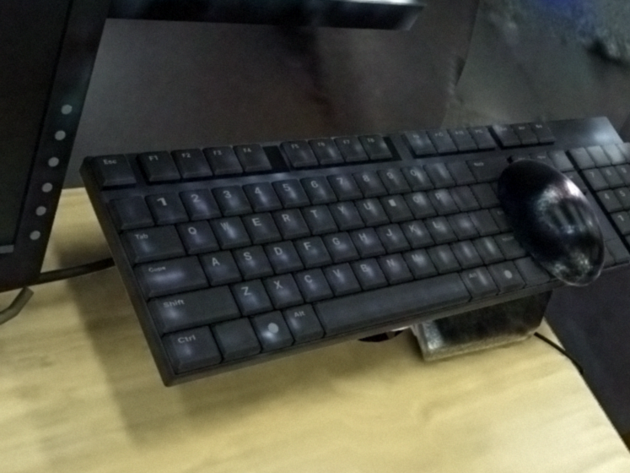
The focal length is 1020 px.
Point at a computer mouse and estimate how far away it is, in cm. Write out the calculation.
Location: (575, 231)
Endpoints: (511, 163), (597, 277)
Span in the image = sqrt((597 - 511)^2 + (277 - 163)^2) = 143 px
Actual span ≈ 9.1 cm
Distance from the camera = focal length * actual span / span in the image = 1020 * 9.1 / 143 = 64.9 cm
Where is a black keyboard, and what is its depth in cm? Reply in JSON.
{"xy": [412, 210], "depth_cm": 60.5}
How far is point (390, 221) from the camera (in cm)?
59.1
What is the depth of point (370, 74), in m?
2.162
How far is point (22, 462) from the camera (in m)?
0.463
